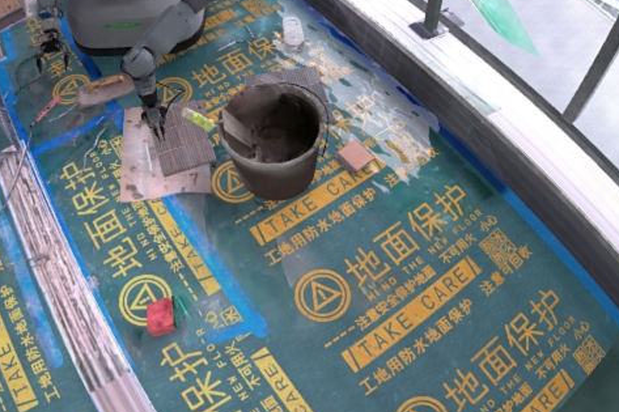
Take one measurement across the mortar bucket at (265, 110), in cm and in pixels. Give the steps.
Actual size ≈ 38.3 cm
Edge pixels: (259, 197), (282, 82)
Apparent size = sqrt((282 - 259)^2 + (197 - 82)^2) = 117 px
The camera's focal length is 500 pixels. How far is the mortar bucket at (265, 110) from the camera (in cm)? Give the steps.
Distance = focal length * actual size / apparent size = 500 * 38.3 / 117 = 163.7 cm
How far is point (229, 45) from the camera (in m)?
2.103
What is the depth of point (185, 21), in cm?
161.2
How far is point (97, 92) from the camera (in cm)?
199.6
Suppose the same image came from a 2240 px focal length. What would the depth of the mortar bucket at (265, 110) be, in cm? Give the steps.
Distance = focal length * actual size / apparent size = 2240 * 38.3 / 117 = 733.3 cm
